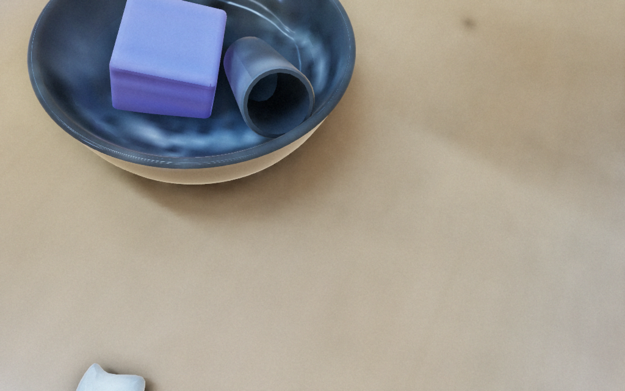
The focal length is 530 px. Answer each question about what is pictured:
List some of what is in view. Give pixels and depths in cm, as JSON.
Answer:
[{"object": "purple block", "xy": [156, 38], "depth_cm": 14.8}]

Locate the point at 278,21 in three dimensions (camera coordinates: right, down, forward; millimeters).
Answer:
(-11, -59, 179)

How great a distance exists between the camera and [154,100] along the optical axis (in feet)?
0.500

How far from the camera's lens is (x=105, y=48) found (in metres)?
0.167

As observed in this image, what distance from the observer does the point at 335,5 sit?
0.541 ft

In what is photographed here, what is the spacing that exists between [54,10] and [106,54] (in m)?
0.019

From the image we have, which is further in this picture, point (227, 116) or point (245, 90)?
point (227, 116)

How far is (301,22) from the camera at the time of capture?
6.90 inches

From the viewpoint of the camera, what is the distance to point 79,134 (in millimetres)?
131

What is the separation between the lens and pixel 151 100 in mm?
152

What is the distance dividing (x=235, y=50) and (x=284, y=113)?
1.06 inches

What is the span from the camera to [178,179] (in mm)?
141

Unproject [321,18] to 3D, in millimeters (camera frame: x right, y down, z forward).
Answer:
(3, -56, 170)

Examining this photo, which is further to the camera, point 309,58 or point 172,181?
point 309,58

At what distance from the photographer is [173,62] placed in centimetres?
14.6

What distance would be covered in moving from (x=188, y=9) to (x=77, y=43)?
0.035 metres

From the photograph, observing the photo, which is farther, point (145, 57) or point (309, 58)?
point (309, 58)

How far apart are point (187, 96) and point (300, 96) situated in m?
0.032
